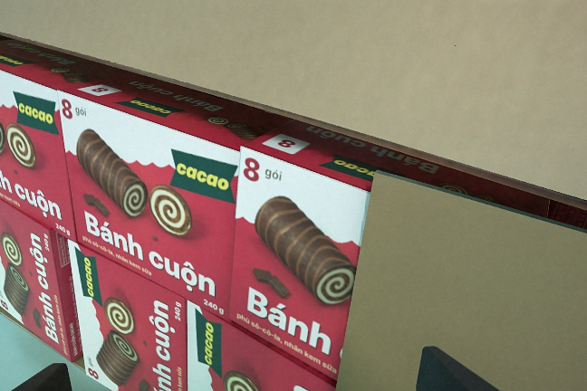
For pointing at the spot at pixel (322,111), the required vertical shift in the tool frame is up.
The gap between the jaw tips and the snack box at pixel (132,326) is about 21 centimetres.
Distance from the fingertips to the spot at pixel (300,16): 13 centimetres.
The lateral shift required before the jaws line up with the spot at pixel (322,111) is 3 centimetres to the right.
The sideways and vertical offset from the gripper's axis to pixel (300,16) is 2 centimetres to the right and 7 centimetres up.
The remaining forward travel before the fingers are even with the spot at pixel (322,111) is 10 centimetres.
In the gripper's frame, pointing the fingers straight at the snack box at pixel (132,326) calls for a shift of 8 centimetres to the left and 12 centimetres down.
